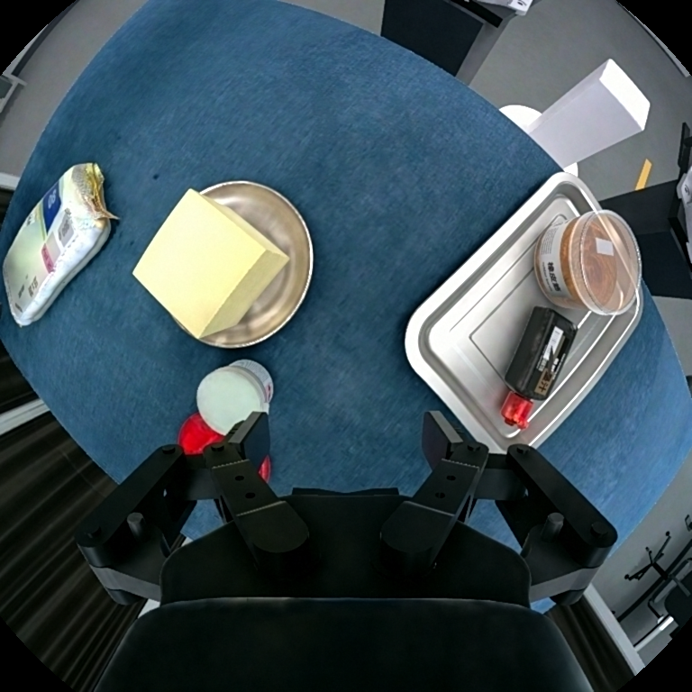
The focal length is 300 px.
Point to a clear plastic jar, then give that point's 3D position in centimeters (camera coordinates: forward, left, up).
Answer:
[556,234], at (19.4, -17.2, 9.1)

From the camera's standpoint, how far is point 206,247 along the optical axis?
0.538 feet

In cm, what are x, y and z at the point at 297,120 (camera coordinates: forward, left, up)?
(21.2, 4.2, 19.8)

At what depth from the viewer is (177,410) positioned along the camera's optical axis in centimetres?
25.9

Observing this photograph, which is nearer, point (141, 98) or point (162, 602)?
point (162, 602)

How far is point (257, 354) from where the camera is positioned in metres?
0.248

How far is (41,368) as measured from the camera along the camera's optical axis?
0.254 meters

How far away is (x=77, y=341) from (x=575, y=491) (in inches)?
16.40

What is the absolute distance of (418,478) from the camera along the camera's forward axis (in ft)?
0.882

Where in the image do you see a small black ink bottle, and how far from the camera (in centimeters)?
(529, 369), 21.3 centimeters

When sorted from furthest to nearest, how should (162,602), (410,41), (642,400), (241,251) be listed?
(410,41) > (642,400) > (241,251) > (162,602)

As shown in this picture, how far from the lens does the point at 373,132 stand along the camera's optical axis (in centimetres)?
21.4

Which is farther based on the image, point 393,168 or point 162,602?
point 393,168

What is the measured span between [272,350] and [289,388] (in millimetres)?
35

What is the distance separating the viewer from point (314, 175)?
8.73 inches

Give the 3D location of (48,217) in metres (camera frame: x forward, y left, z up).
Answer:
(0.175, 0.295, 0.127)

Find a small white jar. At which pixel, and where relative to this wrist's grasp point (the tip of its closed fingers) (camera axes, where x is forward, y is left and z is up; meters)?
(257, 368), offset (0.087, 0.071, 0.023)

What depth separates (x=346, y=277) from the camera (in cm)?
23.7

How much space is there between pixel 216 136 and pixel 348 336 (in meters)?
0.222

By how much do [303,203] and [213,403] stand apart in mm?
171

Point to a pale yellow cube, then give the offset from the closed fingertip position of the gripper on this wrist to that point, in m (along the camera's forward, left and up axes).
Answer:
[205,267], offset (0.018, 0.085, 0.089)
